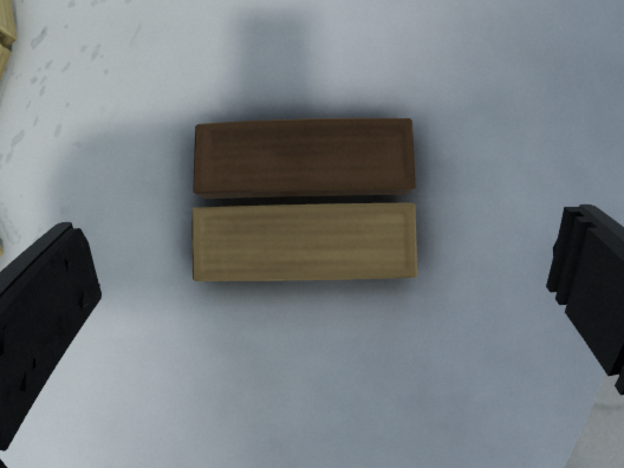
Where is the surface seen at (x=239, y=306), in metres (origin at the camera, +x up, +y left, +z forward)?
(-0.024, 0.024, 0.136)

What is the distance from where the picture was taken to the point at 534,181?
0.134m

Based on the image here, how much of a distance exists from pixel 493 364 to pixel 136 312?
4.87 inches

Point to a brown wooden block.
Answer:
(261, 155)

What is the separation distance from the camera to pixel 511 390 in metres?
0.131

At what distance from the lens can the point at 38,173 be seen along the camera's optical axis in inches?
5.61

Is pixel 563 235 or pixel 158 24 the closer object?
pixel 563 235

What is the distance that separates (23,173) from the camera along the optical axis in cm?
14.3

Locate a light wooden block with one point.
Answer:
(331,252)

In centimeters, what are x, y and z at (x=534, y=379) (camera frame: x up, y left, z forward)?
(-5.2, -7.8, 13.0)

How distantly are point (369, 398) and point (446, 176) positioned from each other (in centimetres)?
7.8

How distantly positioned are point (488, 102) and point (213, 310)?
0.387 ft

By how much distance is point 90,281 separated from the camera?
6.9cm

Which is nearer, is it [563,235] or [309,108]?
[563,235]

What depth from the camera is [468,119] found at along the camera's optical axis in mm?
136

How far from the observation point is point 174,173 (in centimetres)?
13.9

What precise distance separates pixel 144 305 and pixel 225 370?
0.035 meters

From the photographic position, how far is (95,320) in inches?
5.45
